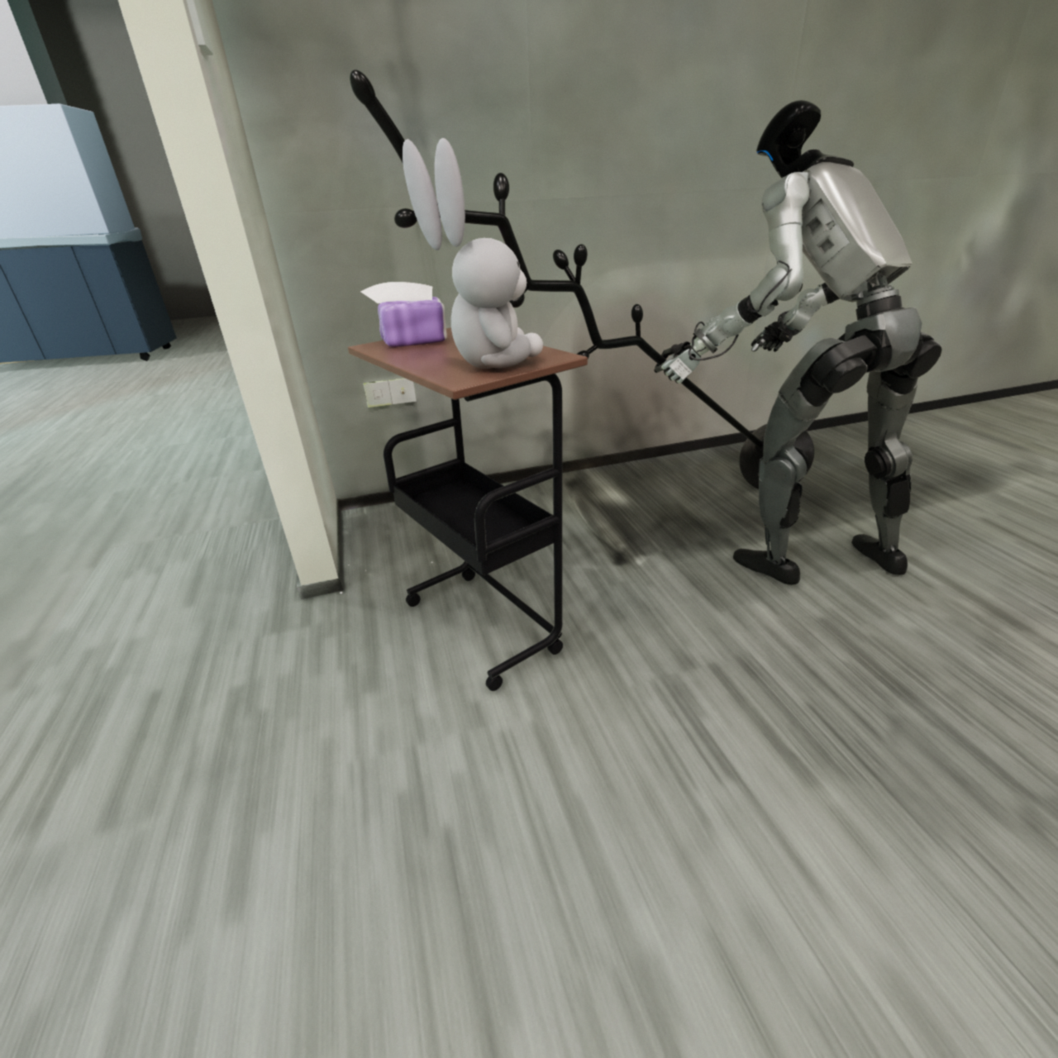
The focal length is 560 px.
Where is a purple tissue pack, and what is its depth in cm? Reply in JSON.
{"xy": [422, 312], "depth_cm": 115.5}
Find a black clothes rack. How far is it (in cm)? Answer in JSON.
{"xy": [569, 286], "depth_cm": 120.7}
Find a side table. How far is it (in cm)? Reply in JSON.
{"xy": [494, 518], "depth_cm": 135.8}
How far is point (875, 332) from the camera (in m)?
1.222
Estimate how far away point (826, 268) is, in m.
1.251
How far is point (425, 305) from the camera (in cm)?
115.3
